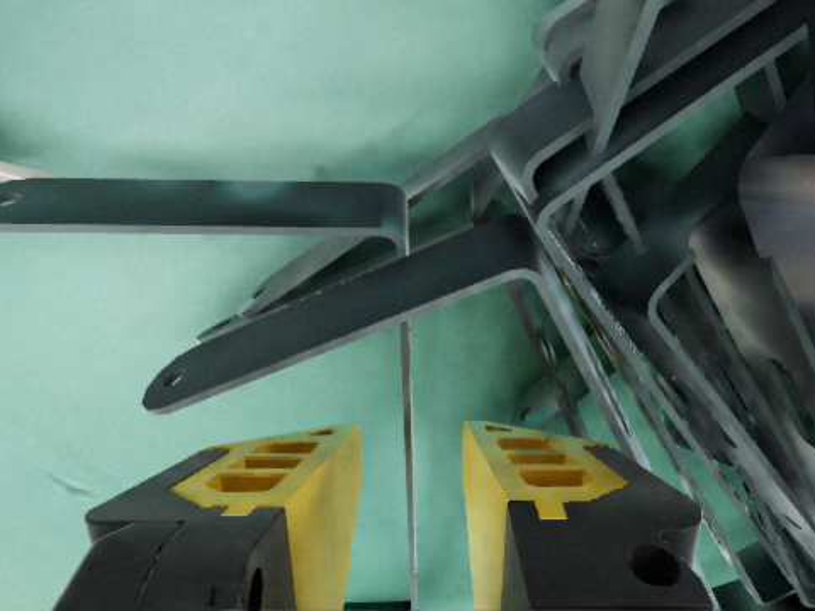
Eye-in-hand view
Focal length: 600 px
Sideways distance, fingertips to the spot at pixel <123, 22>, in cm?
left 6.0
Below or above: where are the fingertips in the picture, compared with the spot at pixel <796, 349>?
below
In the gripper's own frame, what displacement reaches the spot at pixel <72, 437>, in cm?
left 10.6, down 1.9, forward 3.5
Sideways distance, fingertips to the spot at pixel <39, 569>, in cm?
left 13.6
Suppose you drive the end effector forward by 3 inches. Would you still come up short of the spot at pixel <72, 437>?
nope
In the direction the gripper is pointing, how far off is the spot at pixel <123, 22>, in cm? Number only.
1.6
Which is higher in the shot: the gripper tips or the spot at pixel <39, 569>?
the gripper tips
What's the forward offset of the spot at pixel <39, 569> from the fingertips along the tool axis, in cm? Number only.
4.6
